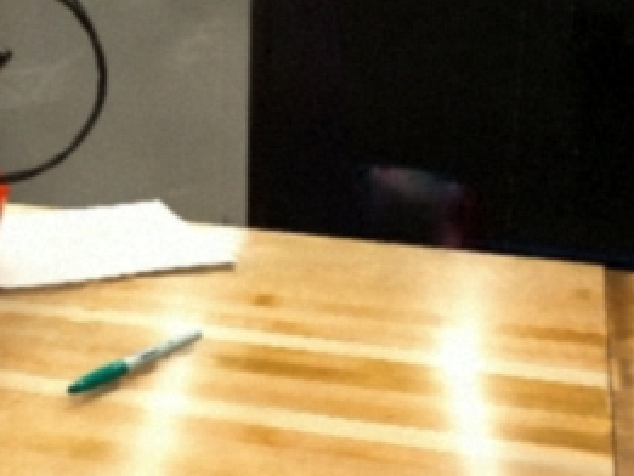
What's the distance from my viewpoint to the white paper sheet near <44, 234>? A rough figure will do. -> Approximately 1.2 m.
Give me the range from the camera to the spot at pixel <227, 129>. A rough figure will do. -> About 2.2 m from the camera.
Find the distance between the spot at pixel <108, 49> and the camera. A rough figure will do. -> Maybe 2.4 m.
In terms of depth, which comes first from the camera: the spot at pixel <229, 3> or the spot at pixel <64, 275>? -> The spot at pixel <64, 275> is nearer.
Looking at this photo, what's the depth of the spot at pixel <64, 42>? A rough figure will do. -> It's about 2.5 m away.
